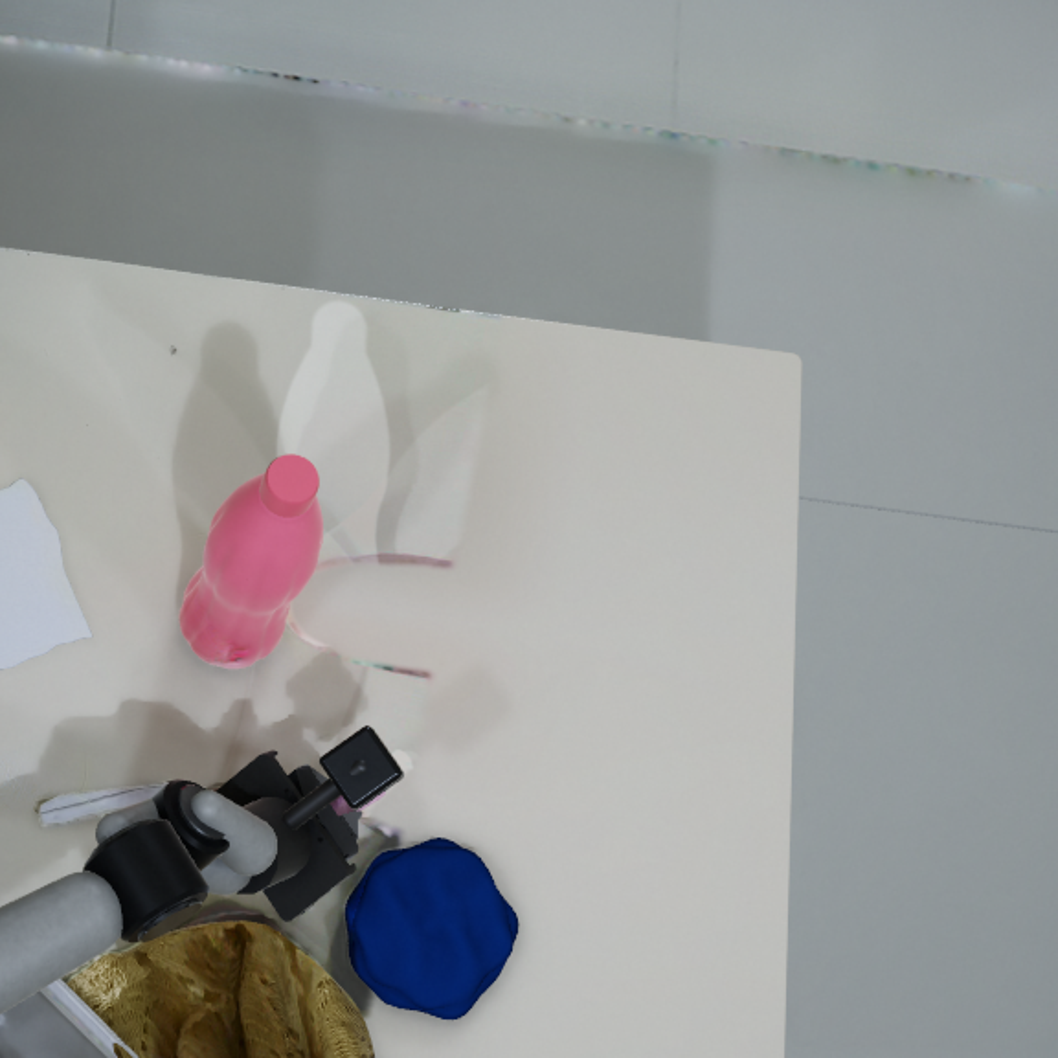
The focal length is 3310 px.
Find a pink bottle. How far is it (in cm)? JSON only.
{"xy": [236, 583], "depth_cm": 222.6}
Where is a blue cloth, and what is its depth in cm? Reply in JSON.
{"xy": [399, 939], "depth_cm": 232.9}
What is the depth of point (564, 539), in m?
2.50
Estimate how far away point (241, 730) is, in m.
2.39
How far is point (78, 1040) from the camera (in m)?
2.28
